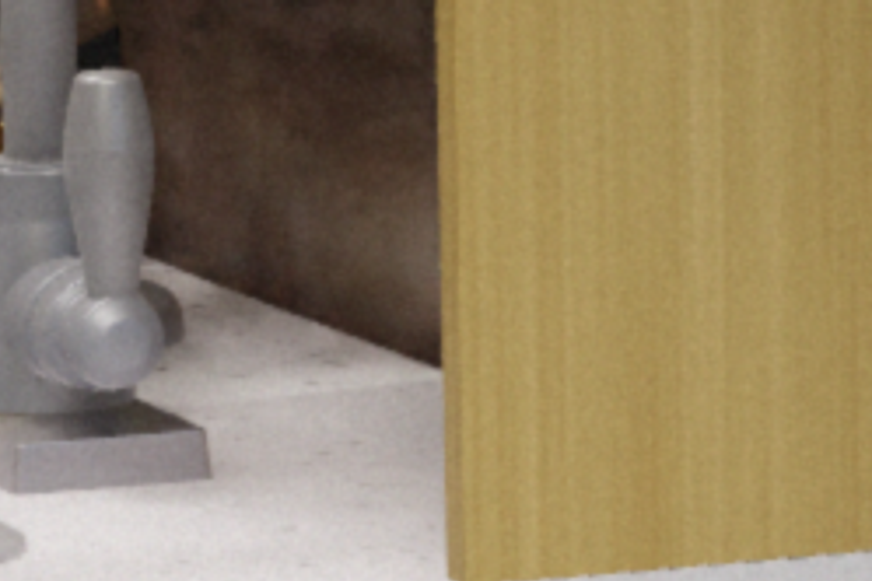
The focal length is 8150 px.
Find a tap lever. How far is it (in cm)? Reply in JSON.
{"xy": [117, 250], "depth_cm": 193.7}
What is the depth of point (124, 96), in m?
1.930
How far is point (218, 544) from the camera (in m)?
1.881
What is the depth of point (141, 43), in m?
2.330
